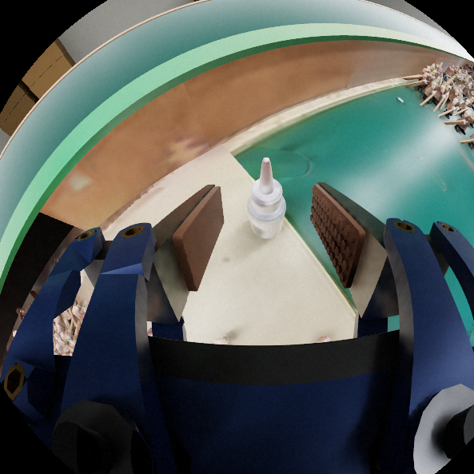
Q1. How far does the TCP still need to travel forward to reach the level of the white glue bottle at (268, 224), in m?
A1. 0.012m

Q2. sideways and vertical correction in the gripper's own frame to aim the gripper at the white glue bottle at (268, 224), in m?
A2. 0.002m to the right / 0.018m down

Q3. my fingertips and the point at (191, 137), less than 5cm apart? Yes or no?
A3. No

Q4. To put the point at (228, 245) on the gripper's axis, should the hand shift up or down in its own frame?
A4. Down

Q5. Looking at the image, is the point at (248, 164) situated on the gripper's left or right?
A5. Left

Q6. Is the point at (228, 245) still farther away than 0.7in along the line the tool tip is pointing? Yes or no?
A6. Yes

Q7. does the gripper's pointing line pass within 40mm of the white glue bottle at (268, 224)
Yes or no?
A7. Yes

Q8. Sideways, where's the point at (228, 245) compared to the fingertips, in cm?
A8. 2.9cm to the left

